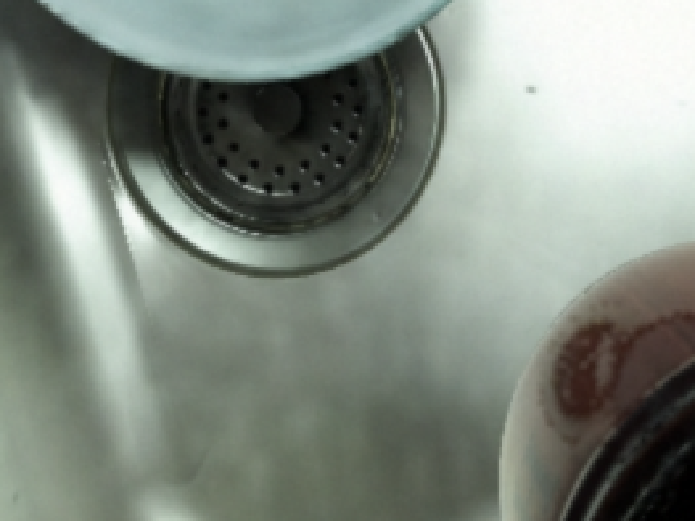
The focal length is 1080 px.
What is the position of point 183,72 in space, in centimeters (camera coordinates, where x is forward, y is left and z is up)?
(30.9, 4.7, 5.4)

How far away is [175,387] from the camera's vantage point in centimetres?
38.6

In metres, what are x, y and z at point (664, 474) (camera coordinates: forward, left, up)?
(0.134, -0.039, -0.027)

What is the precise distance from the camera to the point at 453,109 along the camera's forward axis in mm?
377

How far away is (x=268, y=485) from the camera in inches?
15.37

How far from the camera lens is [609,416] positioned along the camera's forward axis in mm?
155

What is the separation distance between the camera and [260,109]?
0.389 m

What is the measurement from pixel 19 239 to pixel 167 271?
5.2 cm

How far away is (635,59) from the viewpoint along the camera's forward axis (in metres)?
0.374

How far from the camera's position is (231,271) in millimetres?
383

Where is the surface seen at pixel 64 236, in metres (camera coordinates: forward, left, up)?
(0.375, 0.098, 0.008)

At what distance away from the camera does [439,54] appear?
37.5cm

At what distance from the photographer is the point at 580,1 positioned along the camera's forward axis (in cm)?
37.2
